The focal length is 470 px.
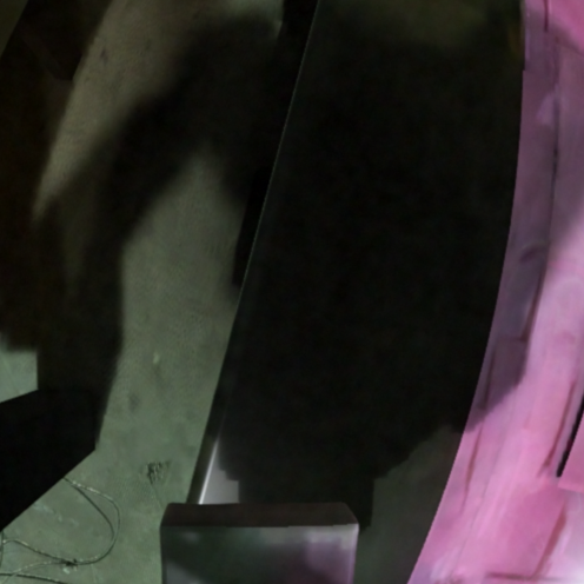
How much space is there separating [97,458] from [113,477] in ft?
0.19

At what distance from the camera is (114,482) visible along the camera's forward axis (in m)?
0.96

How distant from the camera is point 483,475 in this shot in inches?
8.18

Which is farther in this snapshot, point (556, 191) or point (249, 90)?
point (249, 90)

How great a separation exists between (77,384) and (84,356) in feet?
0.22

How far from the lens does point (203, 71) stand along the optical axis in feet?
3.35

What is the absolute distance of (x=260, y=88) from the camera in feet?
3.38

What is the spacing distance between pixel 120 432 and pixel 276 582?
0.96 meters

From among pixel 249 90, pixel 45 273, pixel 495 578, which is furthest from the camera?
pixel 249 90

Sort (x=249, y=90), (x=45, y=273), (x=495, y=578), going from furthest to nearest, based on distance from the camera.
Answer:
(x=249, y=90), (x=45, y=273), (x=495, y=578)

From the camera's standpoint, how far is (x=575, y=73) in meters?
0.22

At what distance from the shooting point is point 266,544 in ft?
0.38

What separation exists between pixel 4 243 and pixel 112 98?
435mm

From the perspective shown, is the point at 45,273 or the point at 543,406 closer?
the point at 543,406

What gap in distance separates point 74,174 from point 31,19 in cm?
38.0

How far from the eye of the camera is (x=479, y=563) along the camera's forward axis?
20.5 cm

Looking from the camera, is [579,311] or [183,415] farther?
[183,415]

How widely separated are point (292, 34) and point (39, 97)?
0.65 m

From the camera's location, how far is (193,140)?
39.81 inches

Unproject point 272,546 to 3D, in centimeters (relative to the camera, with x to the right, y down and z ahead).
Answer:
(-0.4, 6.9, 11.4)

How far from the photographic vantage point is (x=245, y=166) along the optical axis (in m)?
1.02

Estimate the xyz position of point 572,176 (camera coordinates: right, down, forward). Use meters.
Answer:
(0.153, -0.063, 0.218)

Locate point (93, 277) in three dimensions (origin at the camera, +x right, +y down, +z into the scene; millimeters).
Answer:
(-439, -35, 976)
